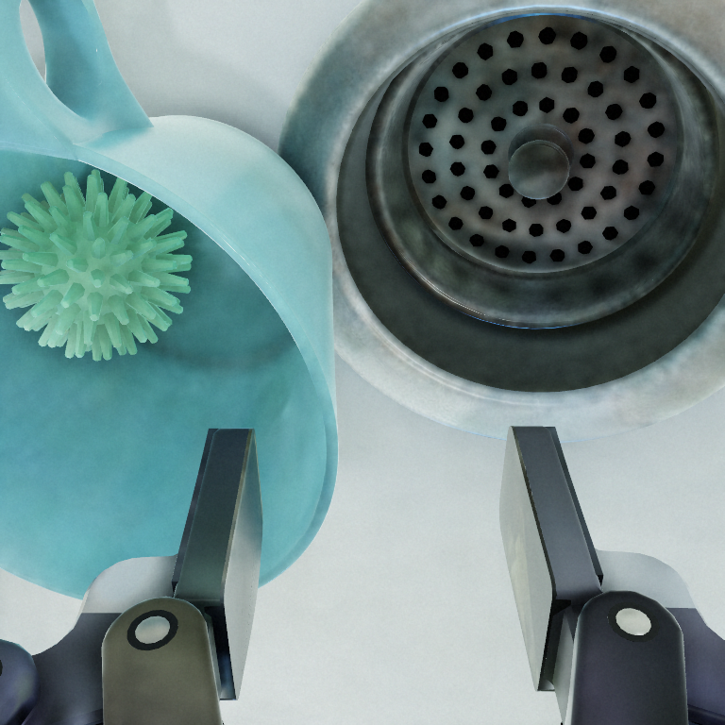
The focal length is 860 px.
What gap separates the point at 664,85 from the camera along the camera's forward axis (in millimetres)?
206

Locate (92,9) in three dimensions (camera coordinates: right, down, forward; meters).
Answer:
(-0.043, -0.056, 0.136)

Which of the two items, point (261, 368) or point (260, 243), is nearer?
point (260, 243)

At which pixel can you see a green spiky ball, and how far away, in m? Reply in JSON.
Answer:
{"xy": [106, 284], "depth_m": 0.174}

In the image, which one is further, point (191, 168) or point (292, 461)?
point (292, 461)

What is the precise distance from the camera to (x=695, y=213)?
0.664 feet

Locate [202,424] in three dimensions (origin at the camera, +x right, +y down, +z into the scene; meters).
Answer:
(-0.037, 0.014, 0.202)

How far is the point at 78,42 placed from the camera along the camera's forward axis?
0.455 feet

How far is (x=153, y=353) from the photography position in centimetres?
21.4

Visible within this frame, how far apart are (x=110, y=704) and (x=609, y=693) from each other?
53mm

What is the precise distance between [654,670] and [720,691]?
0.01m

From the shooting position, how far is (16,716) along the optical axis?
0.09m

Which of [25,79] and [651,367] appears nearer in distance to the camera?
[25,79]

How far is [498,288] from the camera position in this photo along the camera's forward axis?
0.774 feet

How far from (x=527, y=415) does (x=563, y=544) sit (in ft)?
0.32

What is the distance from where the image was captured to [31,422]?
0.626 feet

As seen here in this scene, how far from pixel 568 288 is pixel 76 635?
0.540 feet

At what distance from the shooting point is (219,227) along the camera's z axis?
12.3 cm
